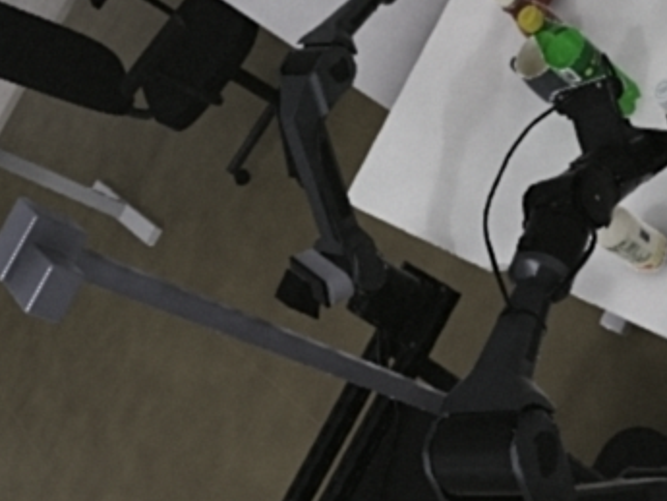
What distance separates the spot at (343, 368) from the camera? approx. 3.4 feet
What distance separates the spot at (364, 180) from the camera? approx. 5.7 feet
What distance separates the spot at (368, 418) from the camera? approx. 4.9 feet
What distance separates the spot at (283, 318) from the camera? approx. 10.0 feet
